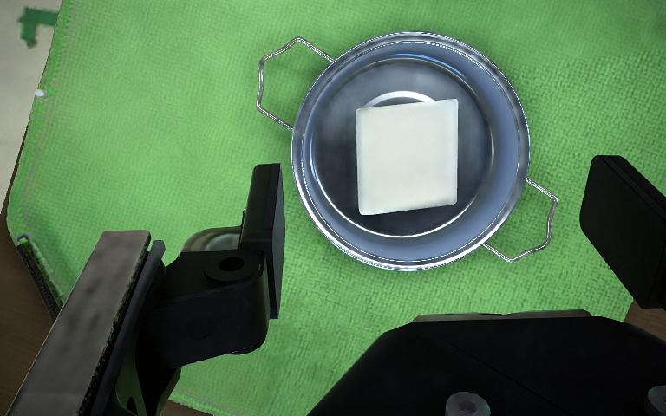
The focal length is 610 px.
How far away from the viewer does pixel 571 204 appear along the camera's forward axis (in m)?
0.284

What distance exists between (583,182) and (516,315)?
0.203 metres

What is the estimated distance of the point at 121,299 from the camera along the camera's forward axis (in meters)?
0.096

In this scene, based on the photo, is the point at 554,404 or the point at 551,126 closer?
the point at 554,404

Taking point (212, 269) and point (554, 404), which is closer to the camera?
point (554, 404)

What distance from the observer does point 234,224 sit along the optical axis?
0.941ft

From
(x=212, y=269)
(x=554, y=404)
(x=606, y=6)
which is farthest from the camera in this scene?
(x=606, y=6)

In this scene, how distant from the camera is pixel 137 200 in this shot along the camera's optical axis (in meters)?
0.286

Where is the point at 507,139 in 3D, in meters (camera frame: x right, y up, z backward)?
(0.076, 0.030, -0.264)

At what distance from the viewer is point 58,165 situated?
0.926 ft

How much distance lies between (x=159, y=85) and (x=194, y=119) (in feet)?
0.072

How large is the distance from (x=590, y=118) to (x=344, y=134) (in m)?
0.113

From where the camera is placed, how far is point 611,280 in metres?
0.290

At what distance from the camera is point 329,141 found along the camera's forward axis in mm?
278

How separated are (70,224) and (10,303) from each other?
0.053m

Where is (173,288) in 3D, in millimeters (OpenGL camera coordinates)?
(-30, -15, -113)

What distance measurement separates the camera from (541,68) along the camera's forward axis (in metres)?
0.276
